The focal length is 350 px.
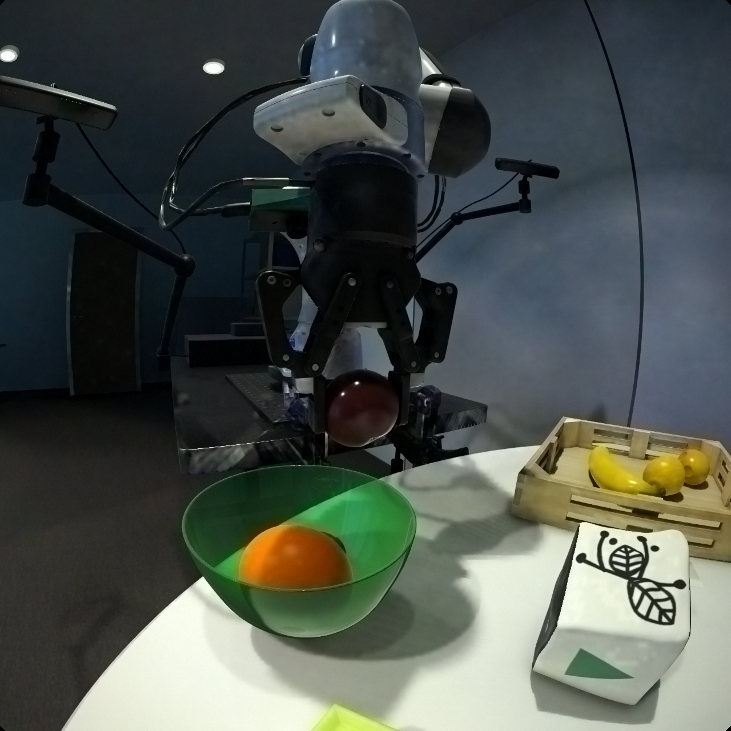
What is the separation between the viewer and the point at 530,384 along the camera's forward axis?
1347mm

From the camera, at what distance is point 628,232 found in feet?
3.054

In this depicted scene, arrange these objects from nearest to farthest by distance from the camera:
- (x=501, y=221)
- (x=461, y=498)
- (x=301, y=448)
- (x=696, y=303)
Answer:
(x=461, y=498) → (x=301, y=448) → (x=696, y=303) → (x=501, y=221)

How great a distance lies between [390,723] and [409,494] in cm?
28.9

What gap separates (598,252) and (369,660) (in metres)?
1.353

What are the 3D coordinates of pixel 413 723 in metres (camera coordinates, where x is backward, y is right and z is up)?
(-0.120, 0.026, -0.195)

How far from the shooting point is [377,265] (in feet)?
0.738

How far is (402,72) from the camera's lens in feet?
0.605

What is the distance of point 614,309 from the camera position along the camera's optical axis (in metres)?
1.016

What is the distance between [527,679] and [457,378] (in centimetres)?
161.5

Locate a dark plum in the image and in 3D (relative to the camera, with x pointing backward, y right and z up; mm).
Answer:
(350,403), at (-220, -9, -24)

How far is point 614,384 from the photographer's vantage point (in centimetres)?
103.0

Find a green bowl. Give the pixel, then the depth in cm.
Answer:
(331, 500), 28.2 cm

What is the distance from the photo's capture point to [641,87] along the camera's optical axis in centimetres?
72.2

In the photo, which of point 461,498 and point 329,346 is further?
point 461,498

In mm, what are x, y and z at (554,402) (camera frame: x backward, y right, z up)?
(-1249, 743, -145)

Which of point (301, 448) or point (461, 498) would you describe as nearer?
point (461, 498)

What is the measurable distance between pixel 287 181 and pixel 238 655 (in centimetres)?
31.0

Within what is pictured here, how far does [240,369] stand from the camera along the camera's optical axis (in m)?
1.073
